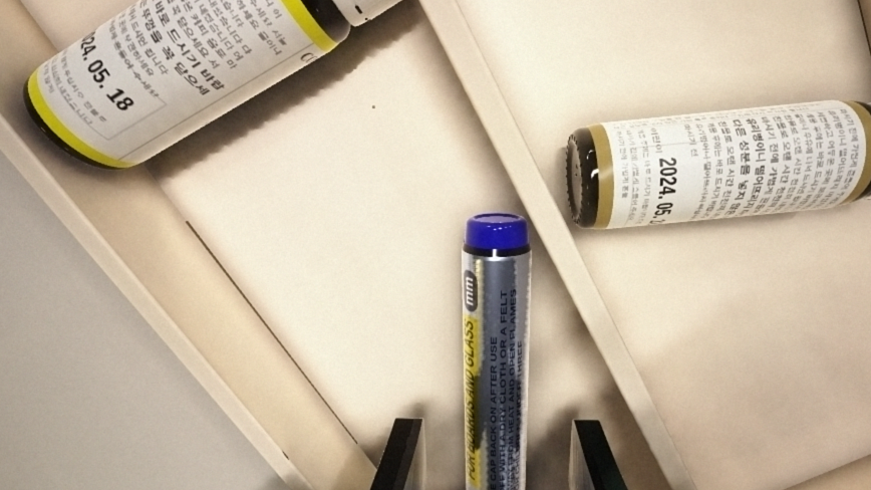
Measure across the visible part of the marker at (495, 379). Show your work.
Actual size ≈ 1.7 cm
Endpoints: (463, 379), (527, 379)
Size in pixels = 527 - 463 = 64 px
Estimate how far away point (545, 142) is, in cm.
11.4
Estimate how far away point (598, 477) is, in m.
0.10
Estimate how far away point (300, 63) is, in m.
0.10
